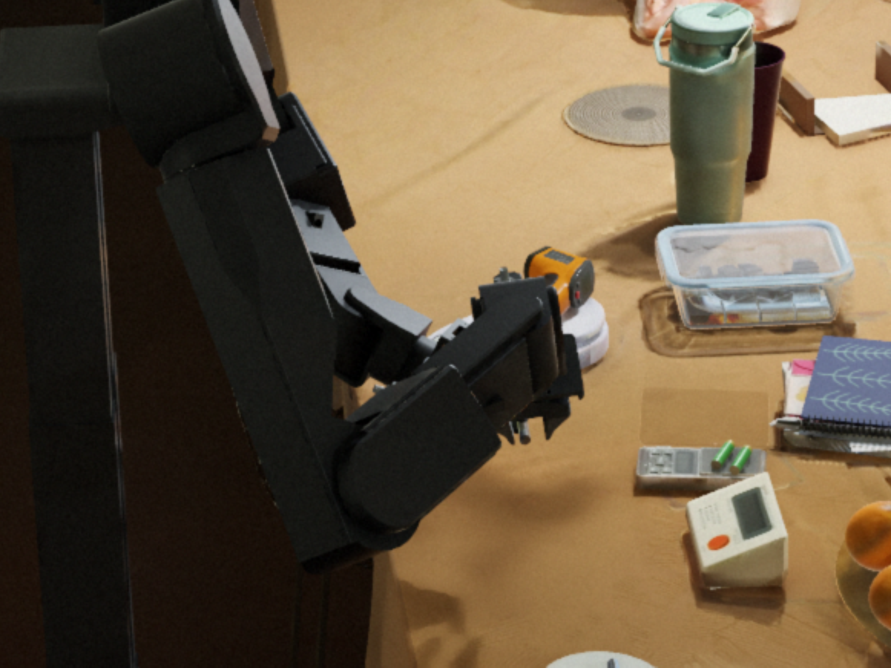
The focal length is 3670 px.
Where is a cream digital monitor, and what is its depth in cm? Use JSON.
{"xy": [743, 553], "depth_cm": 326.5}
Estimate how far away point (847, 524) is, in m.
3.387
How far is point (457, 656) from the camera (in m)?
3.190
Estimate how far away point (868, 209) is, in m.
4.024
